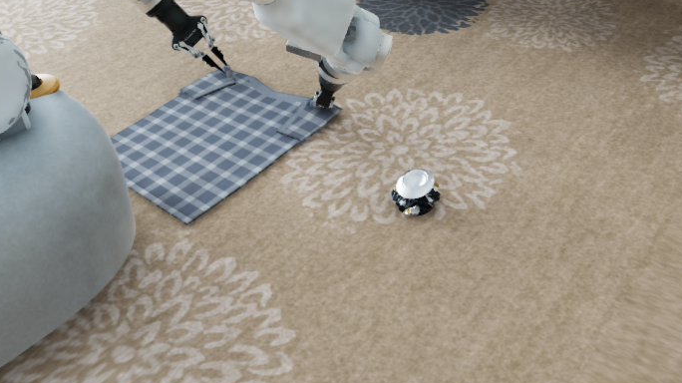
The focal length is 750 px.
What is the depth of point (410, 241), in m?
1.175
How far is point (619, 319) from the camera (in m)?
1.031
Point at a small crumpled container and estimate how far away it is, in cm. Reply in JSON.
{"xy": [416, 194], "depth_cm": 119.3}
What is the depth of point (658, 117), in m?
1.405
